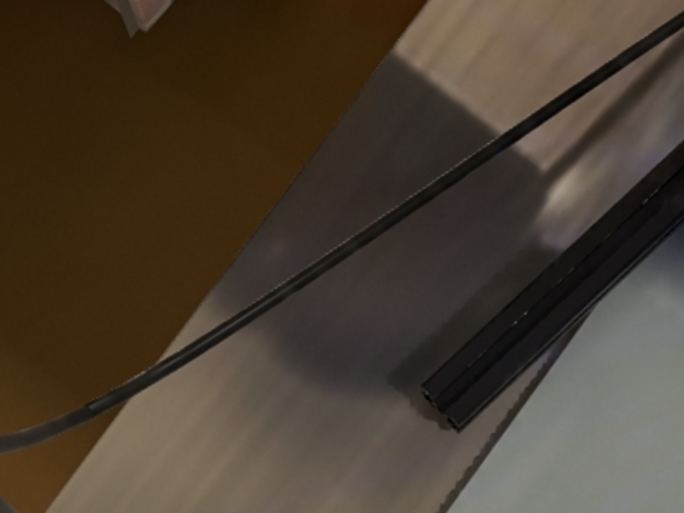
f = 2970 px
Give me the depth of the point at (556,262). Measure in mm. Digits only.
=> 1076
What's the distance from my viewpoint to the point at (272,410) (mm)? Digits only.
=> 1095
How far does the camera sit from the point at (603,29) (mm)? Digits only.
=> 1124
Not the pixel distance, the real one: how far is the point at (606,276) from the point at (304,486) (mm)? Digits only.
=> 134
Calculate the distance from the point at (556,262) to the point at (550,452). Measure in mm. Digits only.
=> 69
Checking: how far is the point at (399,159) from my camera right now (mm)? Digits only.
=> 1115
